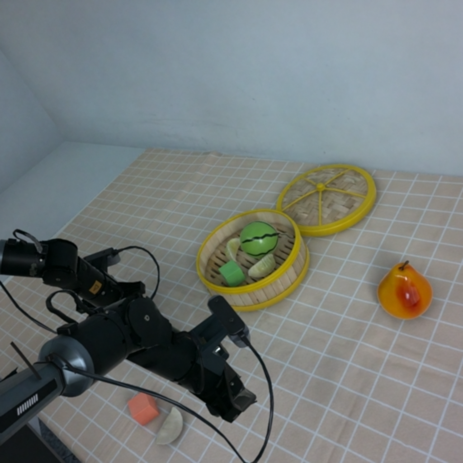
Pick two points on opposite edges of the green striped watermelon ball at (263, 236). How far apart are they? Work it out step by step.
Real span ~ 7.0 cm
Endpoints: (253, 221), (273, 251)
Span in pixels = sqrt((273 - 253)**2 + (251 - 221)**2) = 36 px
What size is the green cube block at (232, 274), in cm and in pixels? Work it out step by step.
Real span ~ 4.7 cm
Endpoints: (225, 264), (239, 283)
Span in pixels = sqrt((239 - 225)**2 + (283 - 264)**2) = 24 px
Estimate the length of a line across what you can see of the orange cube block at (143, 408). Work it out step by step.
Real span ~ 4.8 cm
Endpoints: (135, 396), (151, 420)
Span in pixels = sqrt((151 - 135)**2 + (420 - 396)**2) = 29 px
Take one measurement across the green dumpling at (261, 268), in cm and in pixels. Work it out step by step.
Real span ~ 5.2 cm
Endpoints: (253, 276), (273, 258)
Span in pixels = sqrt((273 - 253)**2 + (276 - 258)**2) = 27 px
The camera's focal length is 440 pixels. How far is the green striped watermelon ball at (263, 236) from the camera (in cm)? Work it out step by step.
Depth = focal length * real span / span in pixels = 440 * 7.0 / 36 = 85.6 cm
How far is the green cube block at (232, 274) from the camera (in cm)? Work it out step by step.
Depth = focal length * real span / span in pixels = 440 * 4.7 / 24 = 86.2 cm
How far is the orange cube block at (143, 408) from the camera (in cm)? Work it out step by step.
Depth = focal length * real span / span in pixels = 440 * 4.8 / 29 = 72.8 cm
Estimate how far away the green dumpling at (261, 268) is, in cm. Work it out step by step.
Depth = focal length * real span / span in pixels = 440 * 5.2 / 27 = 84.7 cm
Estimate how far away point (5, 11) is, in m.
1.472
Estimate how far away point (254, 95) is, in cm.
106.0
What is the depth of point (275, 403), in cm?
68.2
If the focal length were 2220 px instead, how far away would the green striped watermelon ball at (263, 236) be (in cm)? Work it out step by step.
Depth = focal length * real span / span in pixels = 2220 * 7.0 / 36 = 431.7 cm
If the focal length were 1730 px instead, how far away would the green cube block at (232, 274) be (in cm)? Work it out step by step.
Depth = focal length * real span / span in pixels = 1730 * 4.7 / 24 = 338.8 cm
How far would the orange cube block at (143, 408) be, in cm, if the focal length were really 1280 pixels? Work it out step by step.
Depth = focal length * real span / span in pixels = 1280 * 4.8 / 29 = 211.9 cm
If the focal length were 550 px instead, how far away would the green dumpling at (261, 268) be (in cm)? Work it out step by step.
Depth = focal length * real span / span in pixels = 550 * 5.2 / 27 = 105.9 cm
